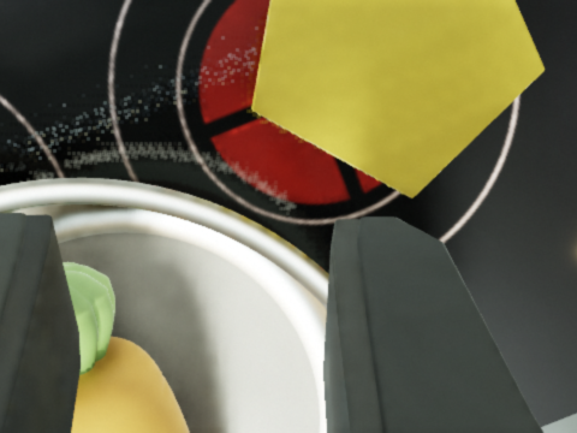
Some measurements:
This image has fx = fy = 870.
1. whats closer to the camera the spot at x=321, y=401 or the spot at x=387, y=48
the spot at x=387, y=48
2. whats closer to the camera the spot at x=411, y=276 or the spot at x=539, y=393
the spot at x=411, y=276
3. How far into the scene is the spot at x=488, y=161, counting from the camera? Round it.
approx. 20 centimeters
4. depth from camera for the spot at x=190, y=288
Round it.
approx. 20 centimeters
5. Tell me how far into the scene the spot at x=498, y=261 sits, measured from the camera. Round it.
approx. 20 centimeters
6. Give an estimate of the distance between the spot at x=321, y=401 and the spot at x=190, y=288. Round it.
approx. 4 centimeters
